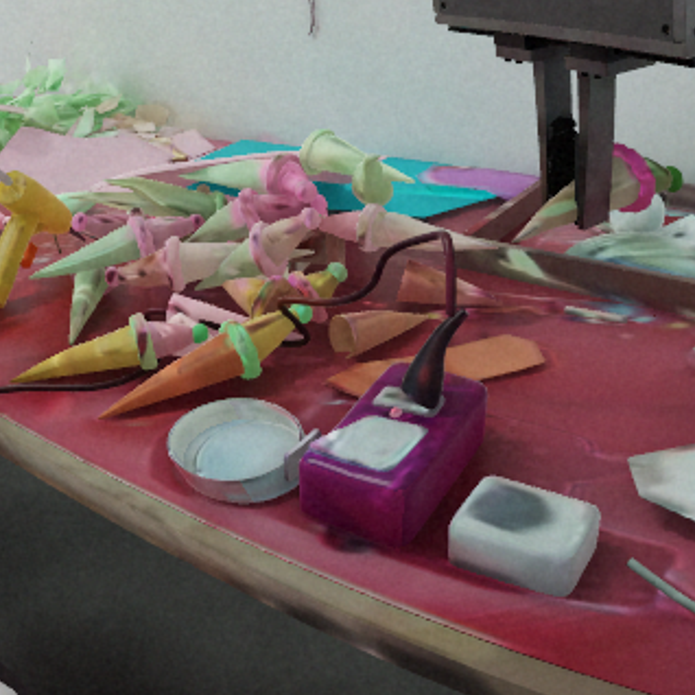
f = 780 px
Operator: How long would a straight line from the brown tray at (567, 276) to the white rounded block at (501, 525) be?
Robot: About 0.277 m.
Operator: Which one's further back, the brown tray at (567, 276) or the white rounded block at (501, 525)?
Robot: The brown tray.
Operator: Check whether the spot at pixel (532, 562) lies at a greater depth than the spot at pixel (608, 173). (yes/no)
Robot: No.
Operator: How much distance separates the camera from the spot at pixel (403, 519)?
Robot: About 0.326 m.
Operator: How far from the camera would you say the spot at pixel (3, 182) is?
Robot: About 0.533 m.
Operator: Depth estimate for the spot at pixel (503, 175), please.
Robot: About 0.762 m.
